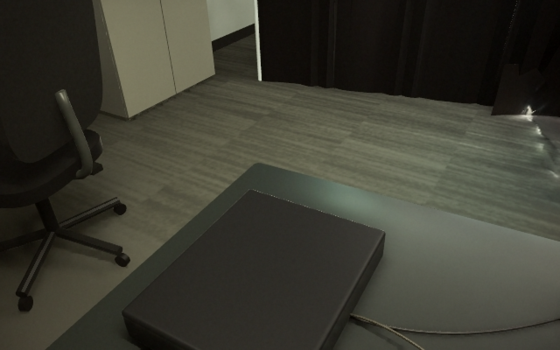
The extra depth of the spot at (422, 202) over the spot at (388, 211) is 1.246 metres.
The extra depth of the dark grey flat box at (262, 258) over the spot at (255, 327) is 0.105 metres.
The extra depth of the spot at (474, 178) over the spot at (247, 262) is 1.577 metres.
The extra depth of the spot at (52, 120) over the spot at (267, 207) is 0.648 metres.
Straight-line distance, the dark grey flat box at (262, 258) to the spot at (52, 120): 1.080 metres.
Going straight from the spot at (474, 178) to the spot at (247, 262) covers 1.891 metres.
Measured in 3D, the distance from the spot at (267, 207) to the spot at (388, 211) is 0.244 metres.
The spot at (255, 327) and the spot at (422, 202) sit about 1.683 metres from each other.
